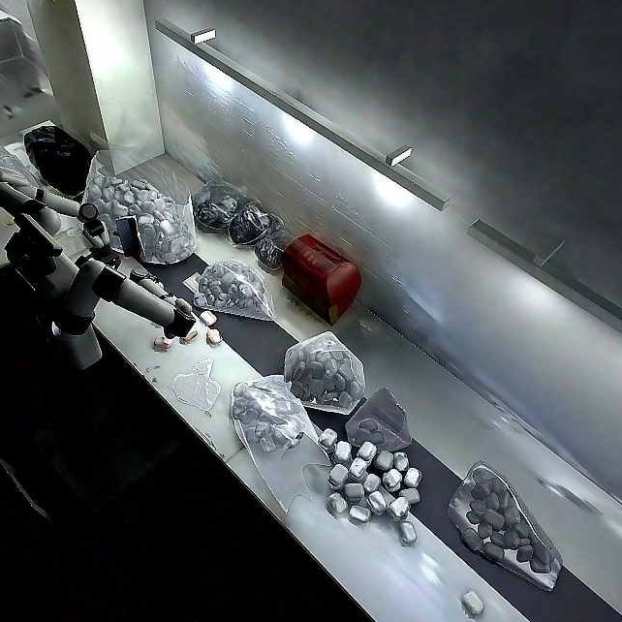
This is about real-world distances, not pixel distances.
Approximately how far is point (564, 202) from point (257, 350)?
1153 mm

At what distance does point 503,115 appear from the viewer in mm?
1374

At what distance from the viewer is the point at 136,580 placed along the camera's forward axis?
2.24 meters

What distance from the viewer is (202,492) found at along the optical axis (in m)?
2.48

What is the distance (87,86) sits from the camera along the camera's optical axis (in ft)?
7.62

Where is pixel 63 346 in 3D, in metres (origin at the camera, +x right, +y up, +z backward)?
(-0.772, -0.110, -1.772)

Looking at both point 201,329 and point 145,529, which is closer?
point 201,329

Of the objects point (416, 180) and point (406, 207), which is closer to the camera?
point (416, 180)

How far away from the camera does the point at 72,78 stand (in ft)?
7.84

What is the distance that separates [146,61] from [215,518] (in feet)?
6.43

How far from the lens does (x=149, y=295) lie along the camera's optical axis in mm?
1587

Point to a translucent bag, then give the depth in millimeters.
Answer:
(276,440), 1745 millimeters

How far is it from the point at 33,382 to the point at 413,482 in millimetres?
1237

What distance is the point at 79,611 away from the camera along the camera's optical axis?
2159 millimetres

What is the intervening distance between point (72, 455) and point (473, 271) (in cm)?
169.0

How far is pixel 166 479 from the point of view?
2503mm

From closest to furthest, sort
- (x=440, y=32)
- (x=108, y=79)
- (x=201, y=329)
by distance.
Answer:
(x=440, y=32)
(x=201, y=329)
(x=108, y=79)

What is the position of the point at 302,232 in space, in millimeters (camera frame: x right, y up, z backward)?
(-33, 320, -2268)

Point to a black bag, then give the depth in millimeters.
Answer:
(48, 147), 2557 millimeters
